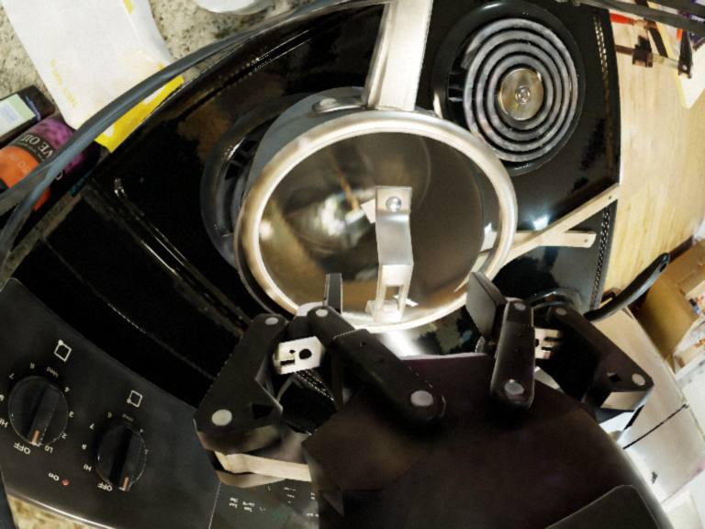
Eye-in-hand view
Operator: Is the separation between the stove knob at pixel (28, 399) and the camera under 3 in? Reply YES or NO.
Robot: NO
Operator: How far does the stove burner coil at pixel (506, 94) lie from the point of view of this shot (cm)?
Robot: 25.1 cm
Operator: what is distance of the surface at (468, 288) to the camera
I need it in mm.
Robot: 166 mm
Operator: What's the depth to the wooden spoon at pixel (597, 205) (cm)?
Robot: 34.3 cm
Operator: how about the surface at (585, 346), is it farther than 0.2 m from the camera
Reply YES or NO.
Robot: NO
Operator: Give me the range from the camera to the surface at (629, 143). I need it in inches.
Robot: 49.9 in
